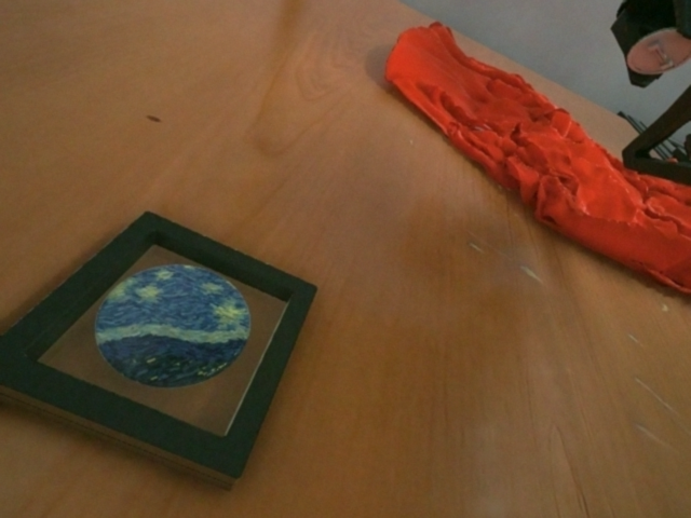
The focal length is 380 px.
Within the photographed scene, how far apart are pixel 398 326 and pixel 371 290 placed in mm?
20

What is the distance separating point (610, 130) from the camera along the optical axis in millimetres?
629

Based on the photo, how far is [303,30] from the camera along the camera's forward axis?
0.392 meters

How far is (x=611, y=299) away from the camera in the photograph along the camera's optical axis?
0.810 feet

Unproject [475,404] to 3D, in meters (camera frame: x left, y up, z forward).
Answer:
(-0.052, -0.058, 0.151)

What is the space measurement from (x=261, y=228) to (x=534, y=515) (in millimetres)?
152

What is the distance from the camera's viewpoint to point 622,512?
0.142 metres

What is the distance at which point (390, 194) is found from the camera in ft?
0.770

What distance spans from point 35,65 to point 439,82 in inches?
12.94

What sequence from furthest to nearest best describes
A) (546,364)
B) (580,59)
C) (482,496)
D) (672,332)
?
(580,59), (672,332), (546,364), (482,496)

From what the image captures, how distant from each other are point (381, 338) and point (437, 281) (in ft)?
0.180

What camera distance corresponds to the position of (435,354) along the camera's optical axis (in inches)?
6.32

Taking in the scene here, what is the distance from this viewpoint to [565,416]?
16.4 centimetres

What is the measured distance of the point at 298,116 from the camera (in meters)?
0.261

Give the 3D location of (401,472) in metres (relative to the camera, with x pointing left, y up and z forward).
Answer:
(-0.018, -0.069, 0.122)

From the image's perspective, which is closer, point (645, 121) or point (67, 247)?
point (67, 247)

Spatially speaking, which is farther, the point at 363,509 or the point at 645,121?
the point at 645,121
